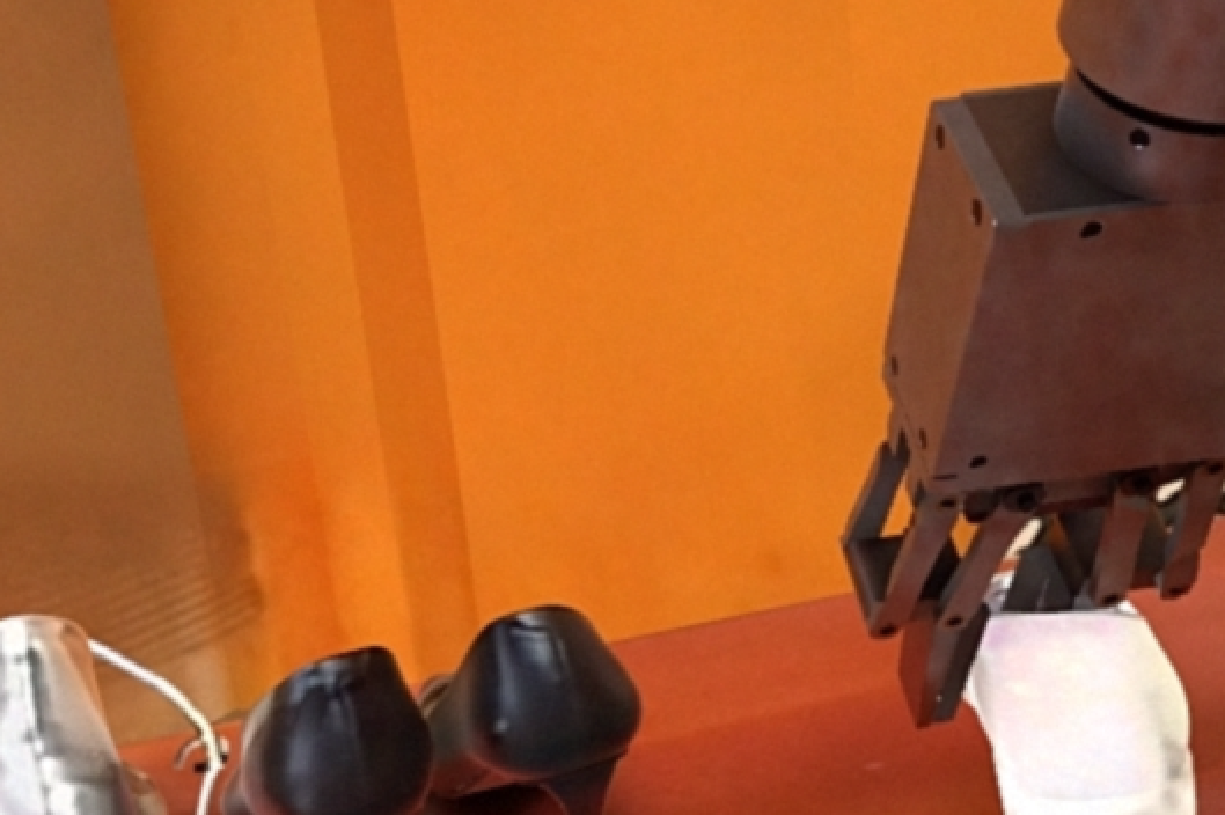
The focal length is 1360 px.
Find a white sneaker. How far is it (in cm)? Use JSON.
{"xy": [1117, 716], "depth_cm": 36.7}
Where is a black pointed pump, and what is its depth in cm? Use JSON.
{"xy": [561, 711], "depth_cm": 45.4}
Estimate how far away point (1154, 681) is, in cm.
37.0
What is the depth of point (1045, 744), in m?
0.372
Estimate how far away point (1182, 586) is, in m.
0.364
